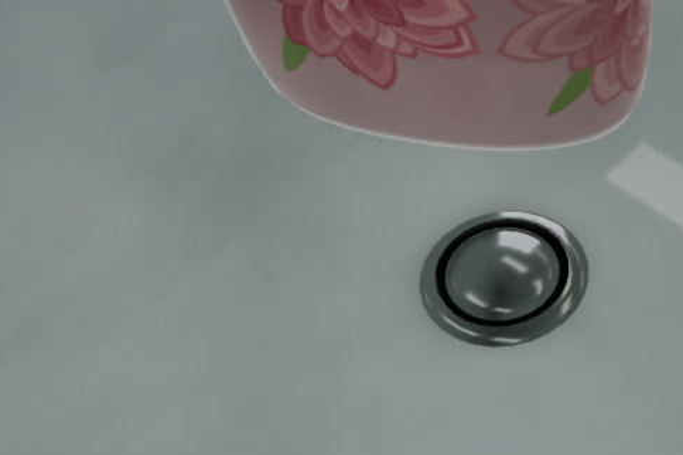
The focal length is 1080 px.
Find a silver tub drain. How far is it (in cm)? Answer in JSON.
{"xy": [525, 281], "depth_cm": 41.4}
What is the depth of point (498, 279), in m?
0.417
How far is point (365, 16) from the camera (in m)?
0.189
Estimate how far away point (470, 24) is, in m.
0.181
